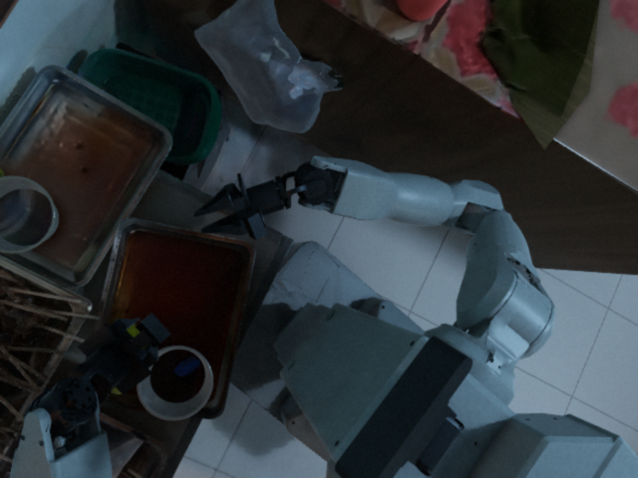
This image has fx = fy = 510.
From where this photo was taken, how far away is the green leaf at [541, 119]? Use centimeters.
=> About 99.6 centimetres
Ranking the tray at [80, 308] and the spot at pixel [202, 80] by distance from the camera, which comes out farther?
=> The spot at pixel [202, 80]
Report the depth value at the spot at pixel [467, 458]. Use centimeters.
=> About 62.0 centimetres
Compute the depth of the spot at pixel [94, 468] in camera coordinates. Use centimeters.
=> About 65.9 centimetres
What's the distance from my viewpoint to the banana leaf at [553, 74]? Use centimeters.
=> About 99.9 centimetres
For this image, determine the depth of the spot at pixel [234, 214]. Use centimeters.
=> About 94.8 centimetres
